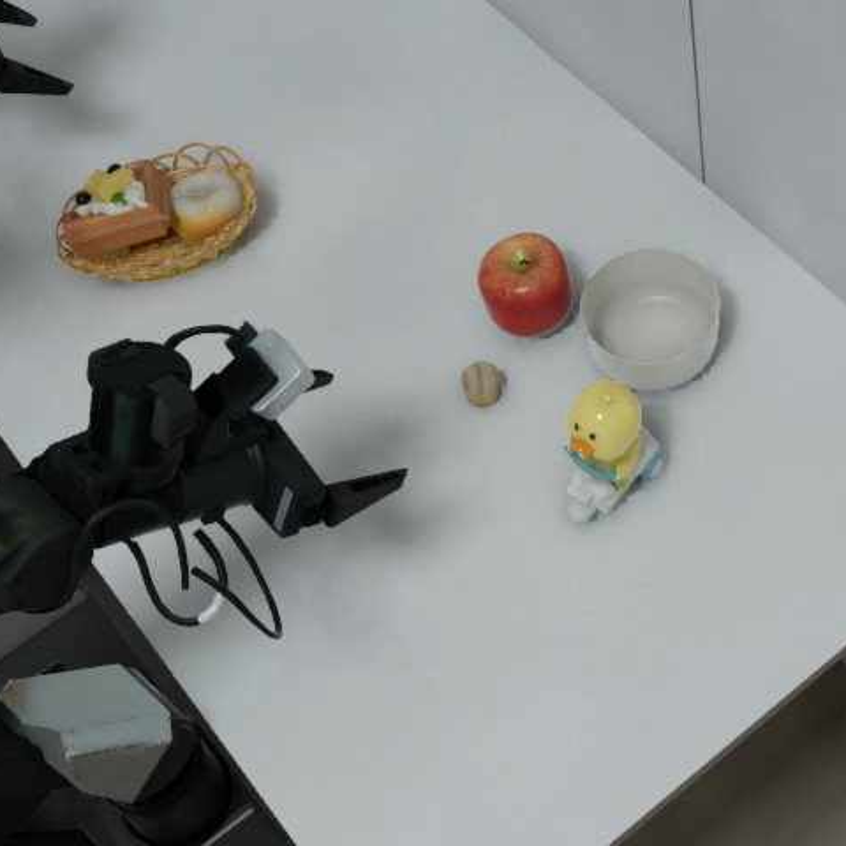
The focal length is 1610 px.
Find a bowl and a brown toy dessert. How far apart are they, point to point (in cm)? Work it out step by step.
Bowl: pixel (642, 307), depth ≈ 132.8 cm
Brown toy dessert: pixel (115, 219), depth ≈ 135.7 cm
Difference across the image ≈ 45.0 cm
Depth difference = 135.7 - 132.8 = 2.9 cm
Distance = √(difference across the image² + depth difference²) = √(45.0² + 2.9²) = 45.1 cm
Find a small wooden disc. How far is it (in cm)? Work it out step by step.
Pixel: (474, 376)
Edge pixels: (476, 363), (487, 407)
Span in the image = √((487 - 476)² + (407 - 363)²) = 45 px
Actual span ≈ 3.7 cm
Distance = focal length × actual span / span in the image = 1610 × 3.7 / 45 = 132.4 cm
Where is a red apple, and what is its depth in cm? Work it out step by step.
Pixel: (526, 289)
Edge pixels: (509, 236), (542, 334)
Span in the image = √((542 - 509)² + (334 - 236)²) = 103 px
Actual span ≈ 8.4 cm
Distance = focal length × actual span / span in the image = 1610 × 8.4 / 103 = 131.3 cm
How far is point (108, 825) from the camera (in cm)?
126.7
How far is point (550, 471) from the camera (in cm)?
126.5
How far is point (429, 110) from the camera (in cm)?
147.5
